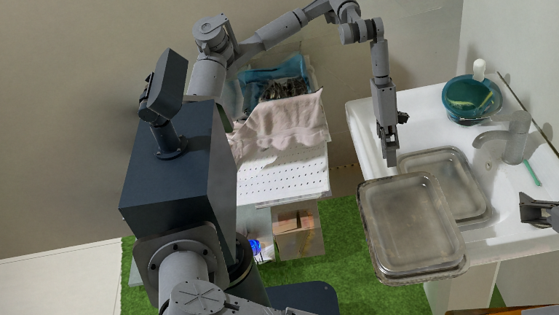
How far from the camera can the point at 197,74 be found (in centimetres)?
115.6

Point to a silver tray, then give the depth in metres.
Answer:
(431, 235), 1.083 metres

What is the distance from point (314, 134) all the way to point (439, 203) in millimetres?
542

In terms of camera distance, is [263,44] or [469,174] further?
[469,174]

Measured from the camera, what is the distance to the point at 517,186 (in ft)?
4.169

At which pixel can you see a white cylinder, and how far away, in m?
[478, 68], 1.389 m

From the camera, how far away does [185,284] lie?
2.184ft

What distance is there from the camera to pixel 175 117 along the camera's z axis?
1.010 meters

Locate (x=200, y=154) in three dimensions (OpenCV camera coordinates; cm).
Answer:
(-14.8, -0.5, 91.2)

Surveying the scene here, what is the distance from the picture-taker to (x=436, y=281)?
167.8 cm

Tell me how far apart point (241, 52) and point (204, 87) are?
19.6cm

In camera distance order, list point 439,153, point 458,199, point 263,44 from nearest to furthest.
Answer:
1. point 263,44
2. point 458,199
3. point 439,153

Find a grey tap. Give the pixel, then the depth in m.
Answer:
(514,136), 1.260 m

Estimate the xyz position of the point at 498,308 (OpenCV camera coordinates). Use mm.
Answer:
(602, 416, 1339)

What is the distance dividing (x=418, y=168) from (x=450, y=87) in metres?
0.260

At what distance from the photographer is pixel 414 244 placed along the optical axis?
1.078m

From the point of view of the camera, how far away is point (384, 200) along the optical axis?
1185 millimetres

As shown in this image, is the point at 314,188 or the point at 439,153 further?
the point at 314,188

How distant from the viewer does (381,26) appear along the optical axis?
1.069 meters

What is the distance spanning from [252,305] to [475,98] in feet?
3.356
